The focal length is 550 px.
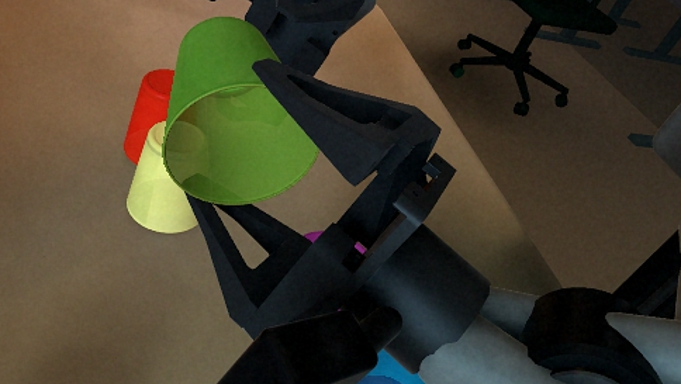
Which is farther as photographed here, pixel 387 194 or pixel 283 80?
pixel 387 194

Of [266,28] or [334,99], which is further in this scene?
[266,28]

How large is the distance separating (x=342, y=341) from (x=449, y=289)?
71mm

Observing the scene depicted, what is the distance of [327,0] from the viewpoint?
35.9cm

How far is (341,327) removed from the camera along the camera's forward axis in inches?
7.40

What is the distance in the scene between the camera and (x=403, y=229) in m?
0.217

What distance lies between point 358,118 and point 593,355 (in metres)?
0.138

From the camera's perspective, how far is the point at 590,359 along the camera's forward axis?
0.214 meters

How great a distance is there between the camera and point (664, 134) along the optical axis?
0.588 m

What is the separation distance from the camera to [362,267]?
23.0 centimetres

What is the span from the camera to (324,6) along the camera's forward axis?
13.99 inches

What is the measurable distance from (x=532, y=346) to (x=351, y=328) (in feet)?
0.284

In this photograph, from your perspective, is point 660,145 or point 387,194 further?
point 660,145

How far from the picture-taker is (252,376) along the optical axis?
0.172 metres

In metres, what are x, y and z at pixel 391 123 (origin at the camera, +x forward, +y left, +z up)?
(0.251, -0.023, 0.031)

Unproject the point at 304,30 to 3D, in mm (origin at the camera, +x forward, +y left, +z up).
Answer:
(429, 28, 127)

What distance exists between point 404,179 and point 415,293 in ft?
0.190
